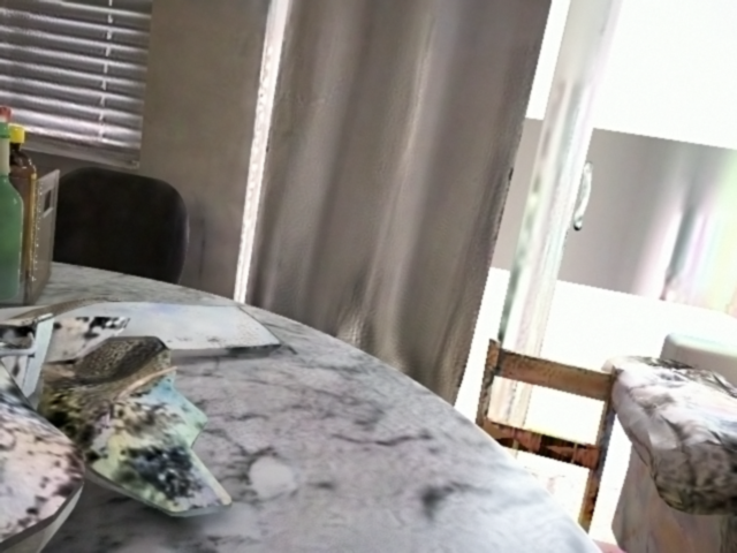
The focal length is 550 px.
> Report the depth value at the cloth located at (116, 402). Measure in centimetres. Format: JSON
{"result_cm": 29.8}
> How far does the spot at (271, 429) lie from the point of view of this shot, in centimetres? Format: JSON
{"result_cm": 38.6}
> quick q: the spot at (188, 355) under 30 cm from the cam? Format: JSON
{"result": false}
